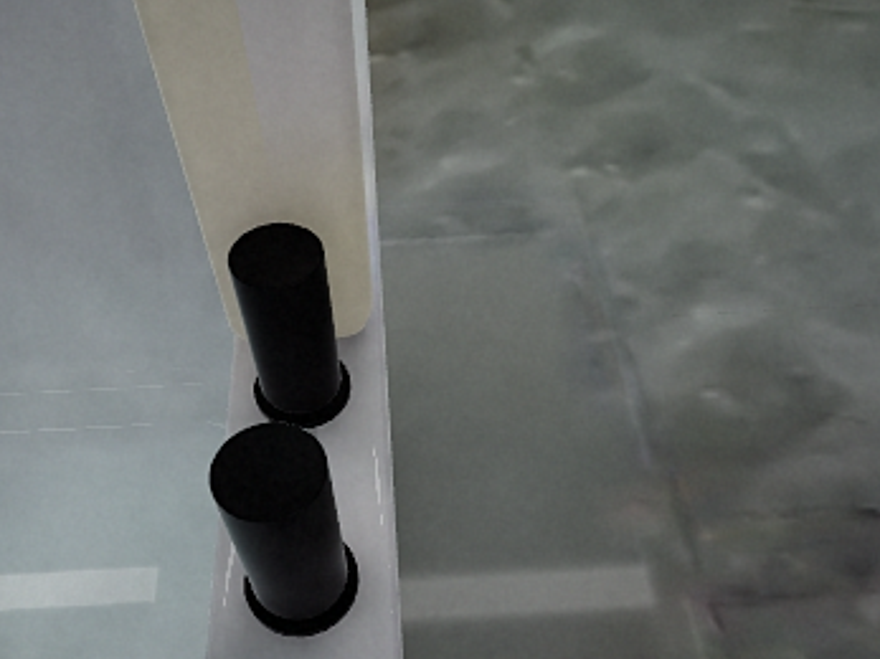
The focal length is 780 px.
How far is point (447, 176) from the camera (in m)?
1.361
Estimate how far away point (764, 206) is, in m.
1.294
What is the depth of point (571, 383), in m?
1.090
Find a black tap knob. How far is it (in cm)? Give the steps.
Location: (282, 267)
Opposite edges: (246, 334), (331, 317)
Apparent size = √((331 - 246)² + (334 - 317)²) = 87 px
Physical size ≈ 3.5 cm
Distance = focal length × physical size / apparent size = 780 × 3.5 / 87 = 31.4 cm
